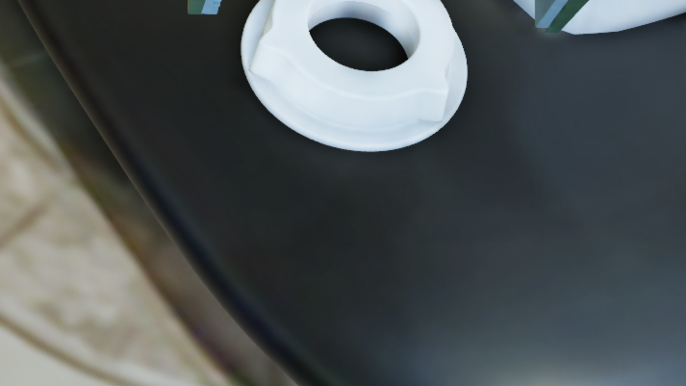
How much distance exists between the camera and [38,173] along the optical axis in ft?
2.37

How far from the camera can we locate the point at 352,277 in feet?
2.23

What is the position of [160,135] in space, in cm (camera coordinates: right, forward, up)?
(-5.1, 70.3, 1.6)

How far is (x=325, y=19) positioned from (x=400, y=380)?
0.392 feet

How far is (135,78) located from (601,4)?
14.1cm

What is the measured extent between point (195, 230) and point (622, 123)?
0.13 meters

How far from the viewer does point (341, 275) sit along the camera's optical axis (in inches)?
26.83

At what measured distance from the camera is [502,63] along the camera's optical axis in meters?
0.74

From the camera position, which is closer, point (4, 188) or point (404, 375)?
point (404, 375)

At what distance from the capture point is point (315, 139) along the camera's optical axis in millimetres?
702

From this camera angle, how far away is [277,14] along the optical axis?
708 mm

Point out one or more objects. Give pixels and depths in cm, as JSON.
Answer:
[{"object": "white plastic ring nut", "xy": [399, 113], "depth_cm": 70.4}]

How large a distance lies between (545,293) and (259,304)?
79 millimetres

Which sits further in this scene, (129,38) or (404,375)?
(129,38)

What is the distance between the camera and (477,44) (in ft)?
2.42

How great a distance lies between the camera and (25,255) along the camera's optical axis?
704 mm

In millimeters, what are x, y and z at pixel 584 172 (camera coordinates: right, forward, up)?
(69, 716, 6)
